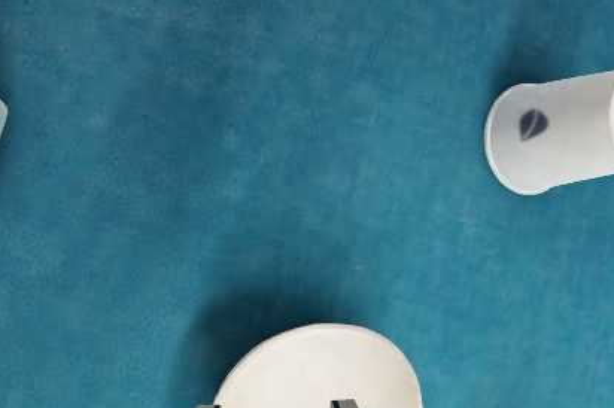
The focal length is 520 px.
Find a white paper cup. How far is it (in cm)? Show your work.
Location: (589, 118)
Endpoints: (571, 77), (595, 176)
Size in the image = √((595 - 571)² + (176 - 77)²) = 102 px
Real size ≈ 5.9 cm
Depth = focal length · real size / size in the image = 520 · 5.9 / 102 = 30.1 cm
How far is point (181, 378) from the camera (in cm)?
29.4
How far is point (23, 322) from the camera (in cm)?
26.5
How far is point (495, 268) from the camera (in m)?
0.36
